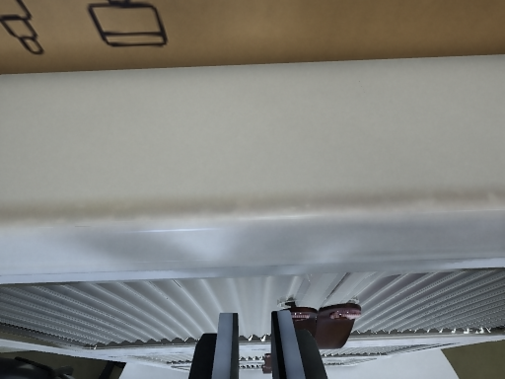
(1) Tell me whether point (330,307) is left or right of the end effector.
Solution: Right
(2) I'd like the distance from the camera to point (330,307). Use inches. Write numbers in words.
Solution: Five inches
